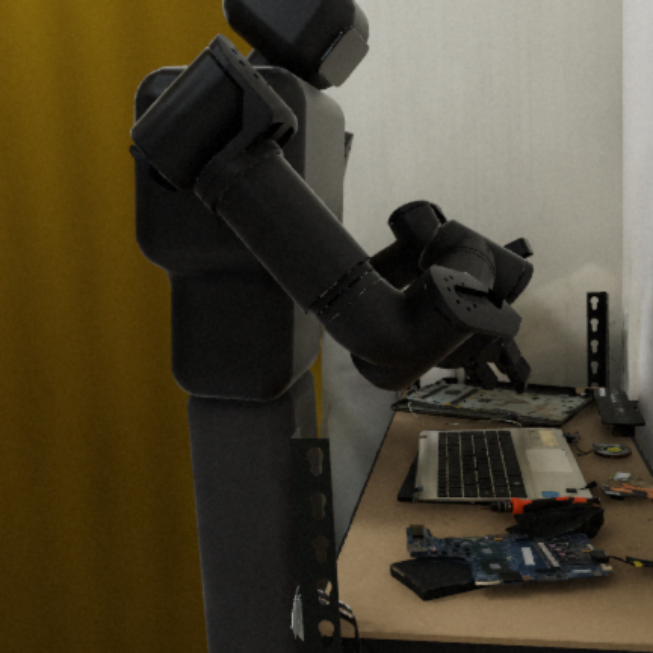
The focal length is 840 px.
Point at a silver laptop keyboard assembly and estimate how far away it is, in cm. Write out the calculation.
Position in the image: (543, 461)
Edge pixels: (417, 466), (577, 463)
Size in the image = √((577 − 417)² + (466 − 463)²) = 160 px
Real size ≈ 20.1 cm
Depth = focal length × real size ÷ size in the image = 840 × 20.1 ÷ 160 = 105.5 cm
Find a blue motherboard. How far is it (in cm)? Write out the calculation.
Position in the image: (543, 566)
Edge pixels: (408, 553), (608, 564)
Size in the image = √((608 − 408)² + (564 − 553)²) = 200 px
Real size ≈ 18.5 cm
Depth = focal length × real size ÷ size in the image = 840 × 18.5 ÷ 200 = 77.7 cm
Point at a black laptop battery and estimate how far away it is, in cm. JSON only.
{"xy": [618, 417], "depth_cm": 121.5}
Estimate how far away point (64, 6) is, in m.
1.58
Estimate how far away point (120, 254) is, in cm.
164.3
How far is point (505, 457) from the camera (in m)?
1.10
